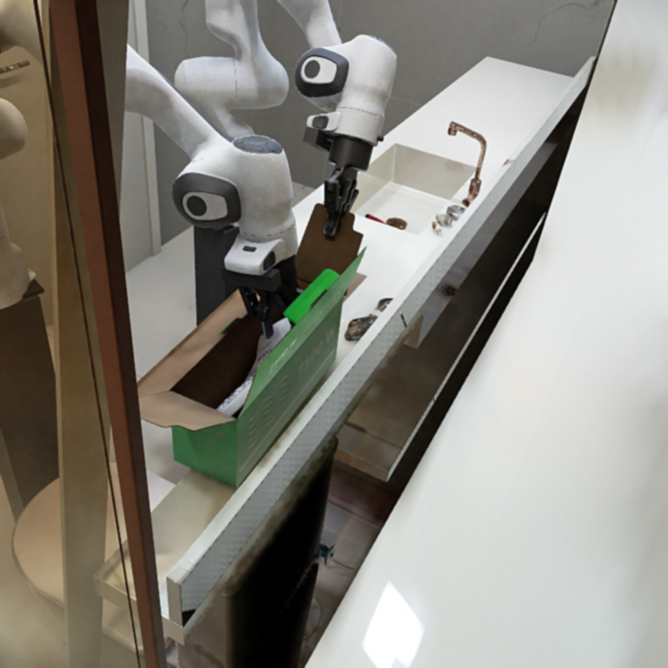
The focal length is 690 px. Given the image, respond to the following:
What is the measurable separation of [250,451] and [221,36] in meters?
0.93

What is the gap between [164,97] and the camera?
1051 mm

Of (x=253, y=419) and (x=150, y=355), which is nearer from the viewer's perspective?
(x=253, y=419)

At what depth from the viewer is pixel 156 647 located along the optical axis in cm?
84.6

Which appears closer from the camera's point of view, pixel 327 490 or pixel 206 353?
pixel 206 353

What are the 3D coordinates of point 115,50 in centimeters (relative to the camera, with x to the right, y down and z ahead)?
(-15.3, -19.8, 48.6)

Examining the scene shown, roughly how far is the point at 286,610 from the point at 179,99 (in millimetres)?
1030

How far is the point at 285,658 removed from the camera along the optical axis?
162.3 cm

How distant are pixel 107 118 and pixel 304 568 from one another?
121.0 centimetres

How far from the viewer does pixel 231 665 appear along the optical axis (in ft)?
4.09

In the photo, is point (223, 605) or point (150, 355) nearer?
point (223, 605)

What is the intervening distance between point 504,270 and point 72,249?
249.5cm

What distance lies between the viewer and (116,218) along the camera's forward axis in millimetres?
494

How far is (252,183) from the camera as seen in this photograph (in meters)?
1.00

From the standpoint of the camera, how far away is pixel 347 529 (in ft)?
7.05

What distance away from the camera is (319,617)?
1.92 metres

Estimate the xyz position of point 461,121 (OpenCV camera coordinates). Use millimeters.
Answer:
(451, -753, 2457)
